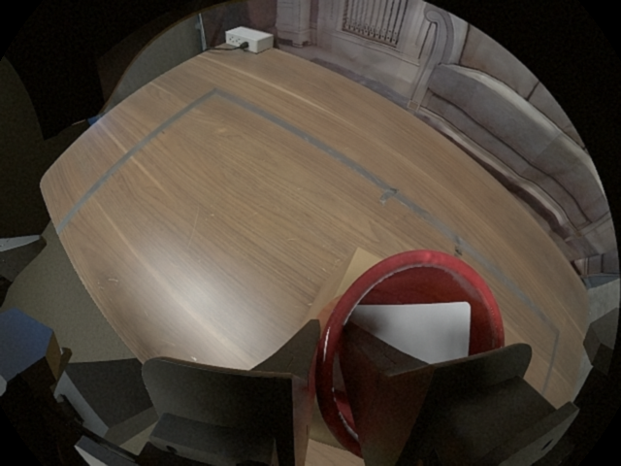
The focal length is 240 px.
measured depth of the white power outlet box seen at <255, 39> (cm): 52
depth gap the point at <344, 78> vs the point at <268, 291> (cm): 23
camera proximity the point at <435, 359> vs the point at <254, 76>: point at <435, 359>
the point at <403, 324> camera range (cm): 12
